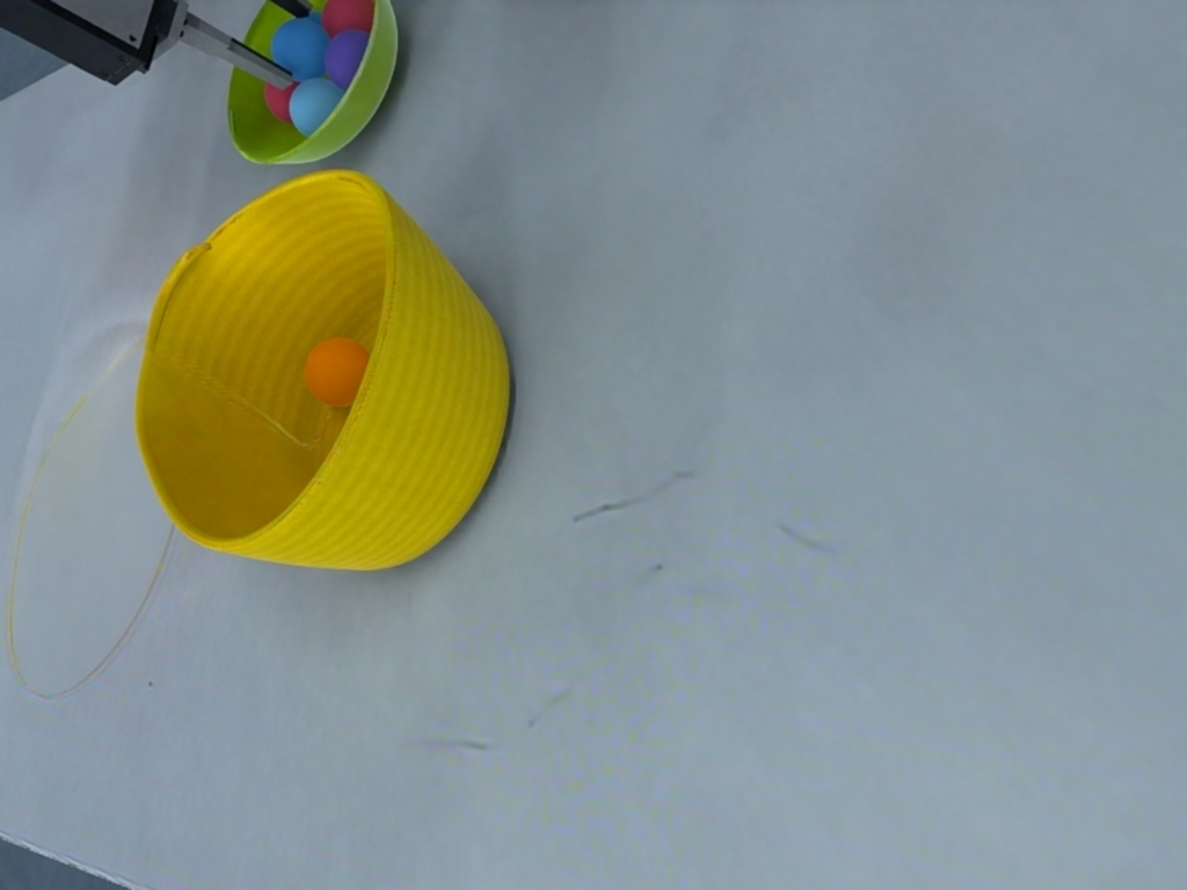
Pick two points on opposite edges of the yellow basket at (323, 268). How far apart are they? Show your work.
Real size ≈ 19.2 cm
Edges: (164, 508), (464, 280)
Apparent size = √((464 − 164)² + (508 − 280)²) = 377 px
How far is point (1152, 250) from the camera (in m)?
0.398
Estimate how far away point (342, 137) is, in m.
0.706
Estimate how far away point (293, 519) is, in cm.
49.8
